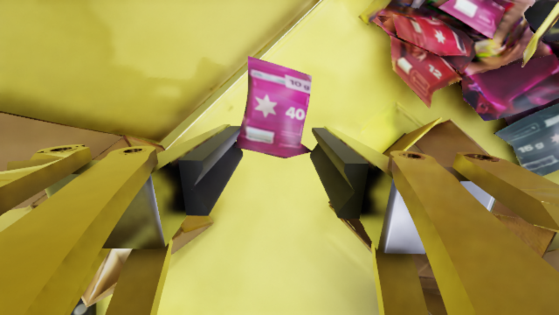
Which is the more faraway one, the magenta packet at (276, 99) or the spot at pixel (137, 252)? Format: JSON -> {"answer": "magenta packet at (276, 99)"}
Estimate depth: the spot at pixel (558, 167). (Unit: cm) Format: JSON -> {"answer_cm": 18.3}
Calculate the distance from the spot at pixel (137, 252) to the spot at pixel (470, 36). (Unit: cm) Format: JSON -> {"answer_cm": 27.8}
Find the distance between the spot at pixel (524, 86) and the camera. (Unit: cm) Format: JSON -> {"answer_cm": 17.0}
